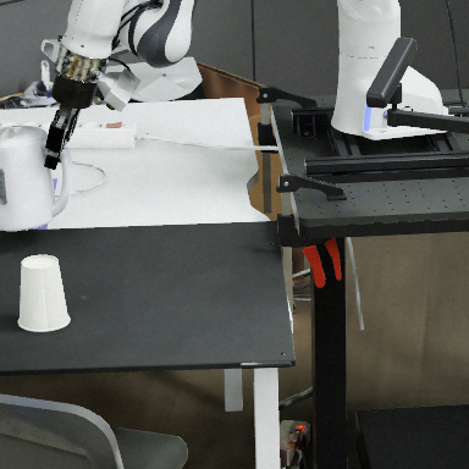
Prompt: gripper aperture needed for the white paper cup at (40, 318)?
Response: Best guess: 0.07 m.

Prompt: Tell me how long the white paper cup at (40, 318) is, end to end.
Response: Around 0.13 m, longest side.

Prompt: What's the distance from my viewpoint to the white electric kettle at (14, 197)?
Response: Looks like 3.79 m.

Prompt: Tell me the distance from the viewpoint to the white paper cup at (40, 318).
Response: It's 3.51 m away.

Prompt: Compute the depth of the white power strip at (90, 139) in camera coordinates.
Response: 4.38 m, roughly.

